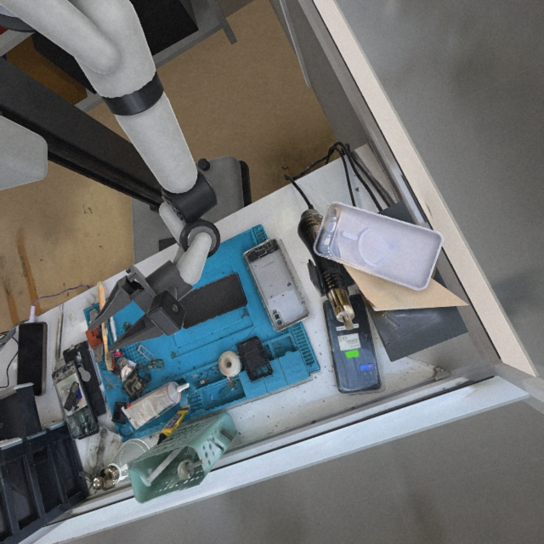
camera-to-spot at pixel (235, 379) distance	68 cm
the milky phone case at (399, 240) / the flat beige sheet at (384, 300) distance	8 cm
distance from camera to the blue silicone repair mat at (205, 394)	69 cm
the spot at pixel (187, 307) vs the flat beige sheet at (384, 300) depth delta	28 cm
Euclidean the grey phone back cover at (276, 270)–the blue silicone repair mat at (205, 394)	28 cm
